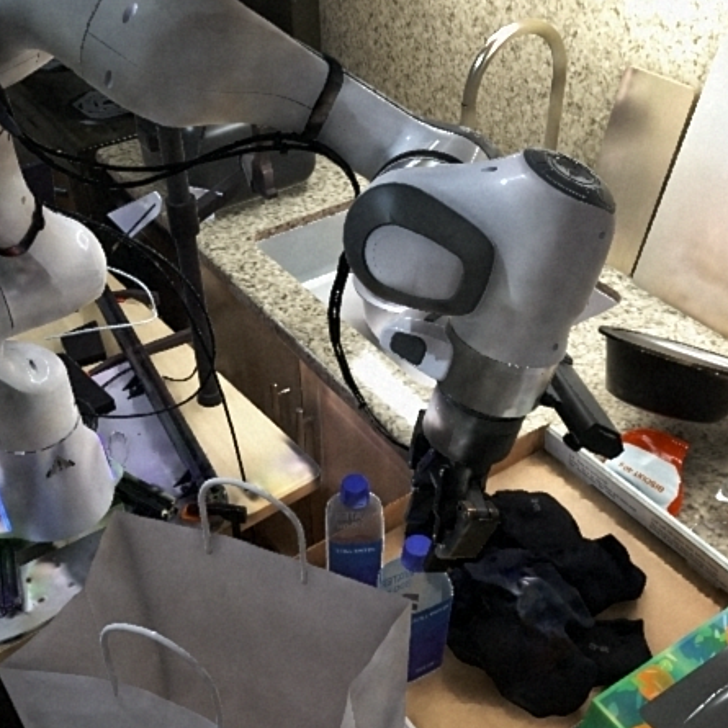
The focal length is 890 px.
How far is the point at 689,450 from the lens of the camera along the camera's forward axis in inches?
46.54

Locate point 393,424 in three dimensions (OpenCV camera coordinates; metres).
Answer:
(0.040, 0.084, 1.230)

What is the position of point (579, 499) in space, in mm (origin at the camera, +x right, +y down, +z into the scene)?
(267, 169, 1107)

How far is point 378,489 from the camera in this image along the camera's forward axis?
1.40 meters

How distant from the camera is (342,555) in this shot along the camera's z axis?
0.91 meters

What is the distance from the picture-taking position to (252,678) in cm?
74.4

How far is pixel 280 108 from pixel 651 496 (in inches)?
26.51

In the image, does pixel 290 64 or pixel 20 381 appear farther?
pixel 20 381

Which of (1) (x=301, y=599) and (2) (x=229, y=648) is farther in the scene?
(2) (x=229, y=648)

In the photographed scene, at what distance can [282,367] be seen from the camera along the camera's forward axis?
156.0 centimetres

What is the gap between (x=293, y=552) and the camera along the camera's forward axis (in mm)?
1901

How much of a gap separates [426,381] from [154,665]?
0.85 meters

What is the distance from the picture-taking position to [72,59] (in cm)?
63.3

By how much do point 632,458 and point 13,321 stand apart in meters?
0.74

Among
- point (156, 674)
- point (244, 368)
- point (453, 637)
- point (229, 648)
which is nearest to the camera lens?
point (229, 648)

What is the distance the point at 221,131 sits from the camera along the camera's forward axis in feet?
5.22

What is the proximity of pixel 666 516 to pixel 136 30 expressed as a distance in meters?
0.78
